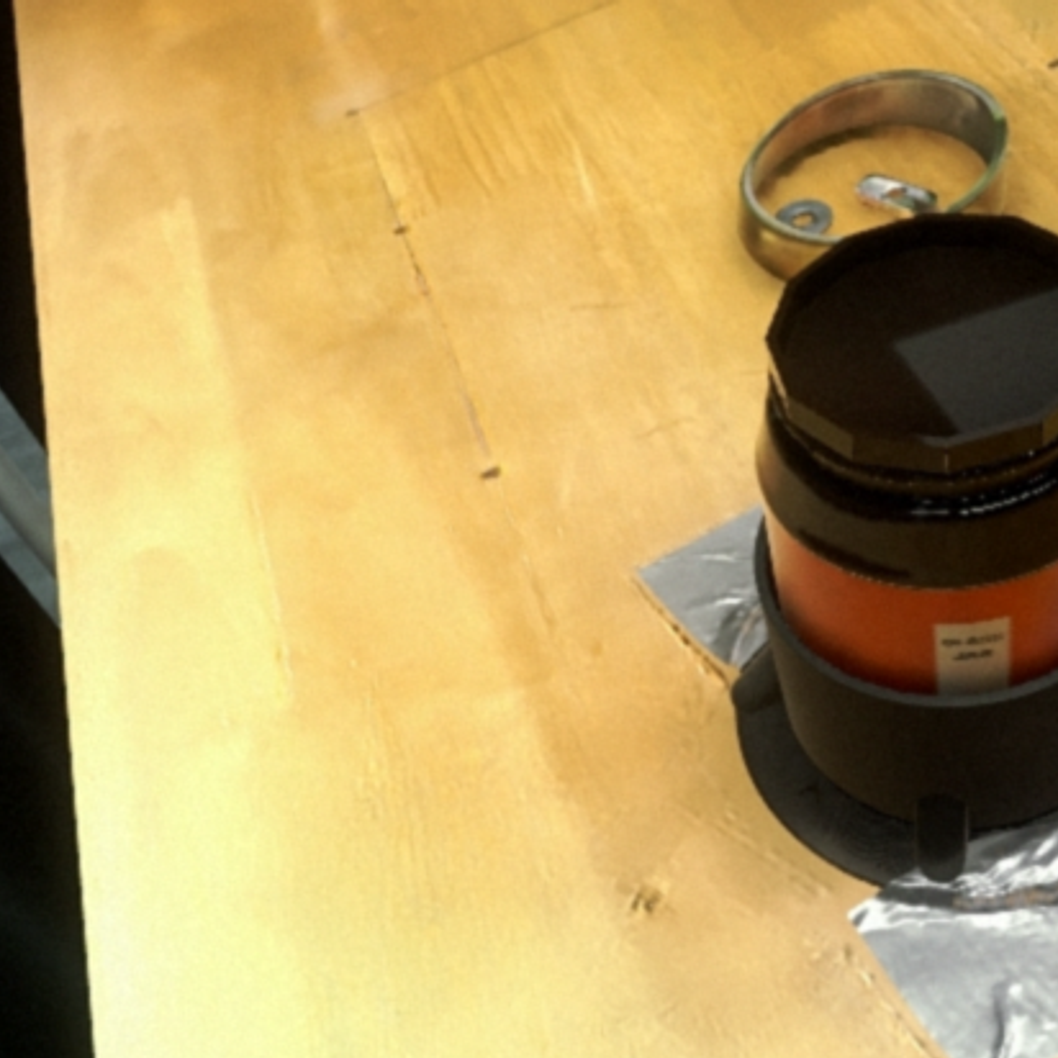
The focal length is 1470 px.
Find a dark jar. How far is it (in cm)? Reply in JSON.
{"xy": [910, 347], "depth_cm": 27.6}
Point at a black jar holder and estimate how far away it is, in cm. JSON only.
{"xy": [987, 756], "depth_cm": 31.0}
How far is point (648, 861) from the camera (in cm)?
36.8
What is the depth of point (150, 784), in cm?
43.2
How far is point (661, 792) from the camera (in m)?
0.378
